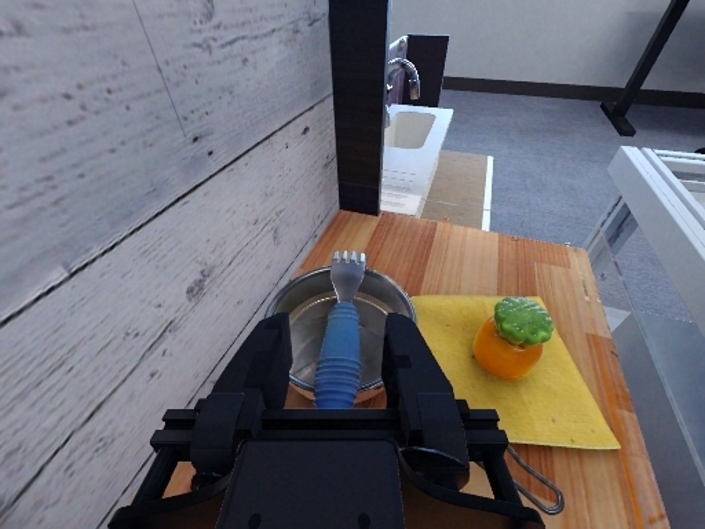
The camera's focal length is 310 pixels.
- In three-dimensional space, how far apart are the fork at <335, 376> and the surface at <201, 284>?
a. 4.3 centimetres b. 8.8 centimetres
- b
- From where the camera is, is the fork at <335, 376> the more distant one compared to the surface at <134, 2>?
a. Yes b. No
- a
- Please tell me the depth of the surface at <201, 284> as seen from the camera.
a. 5.0 centimetres b. 16.8 centimetres c. 9.2 centimetres
- b
- Please tell me the depth of the surface at <628, 182> as seen from the camera.
a. 163.1 centimetres b. 84.0 centimetres c. 316.8 centimetres d. 43.2 centimetres
- d
- The surface at <404, 418> — depth?
a. 15.6 centimetres b. 27.8 centimetres c. 49.4 centimetres d. 8.8 centimetres
- d
- The surface at <70, 10> and the surface at <398, 80>: which one is nearer to the camera?
a. the surface at <70, 10> b. the surface at <398, 80>
- a
